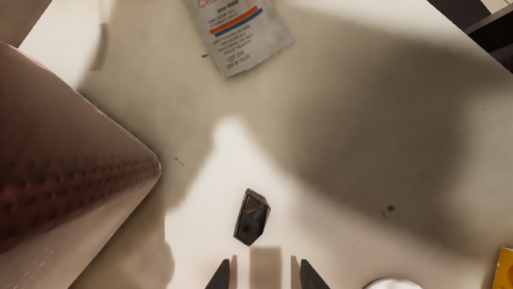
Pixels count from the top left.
the small black block seen at (249,233) width (meters)	0.022
est. length of the small black block seen at (249,233) (meters)	0.041
camera range to the small black block seen at (249,233) (meters)	0.146
